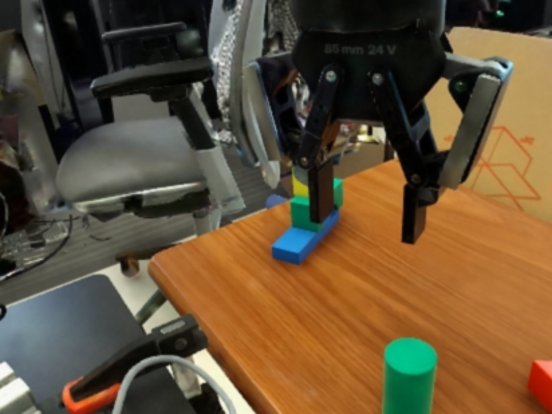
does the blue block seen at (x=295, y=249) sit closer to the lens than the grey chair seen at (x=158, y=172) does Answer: Yes.
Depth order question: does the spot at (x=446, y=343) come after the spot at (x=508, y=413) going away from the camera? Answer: Yes.
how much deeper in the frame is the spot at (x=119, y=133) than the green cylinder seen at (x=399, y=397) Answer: The spot at (x=119, y=133) sits 1273 millimeters further back.
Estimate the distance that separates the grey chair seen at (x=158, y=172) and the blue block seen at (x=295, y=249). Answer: About 874 millimeters apart.
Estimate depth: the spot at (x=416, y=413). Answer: It's 315 millimeters away.
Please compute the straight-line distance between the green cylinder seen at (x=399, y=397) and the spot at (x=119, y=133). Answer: That's roughly 1419 millimeters.
